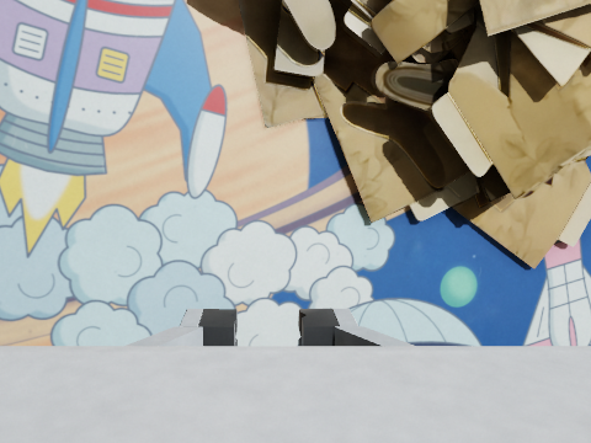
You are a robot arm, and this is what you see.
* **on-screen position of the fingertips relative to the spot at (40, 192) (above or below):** Below
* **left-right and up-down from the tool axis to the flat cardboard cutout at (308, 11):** Right 1.7 centimetres; up 10.7 centimetres
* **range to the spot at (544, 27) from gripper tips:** 16.0 centimetres
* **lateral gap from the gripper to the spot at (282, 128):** Right 0.8 centimetres
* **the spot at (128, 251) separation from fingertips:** 8.9 centimetres
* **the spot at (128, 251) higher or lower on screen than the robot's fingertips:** Higher
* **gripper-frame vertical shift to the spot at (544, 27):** Up 10.0 centimetres
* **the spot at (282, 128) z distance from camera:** 22.1 centimetres
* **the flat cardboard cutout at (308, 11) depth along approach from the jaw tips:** 6.7 centimetres
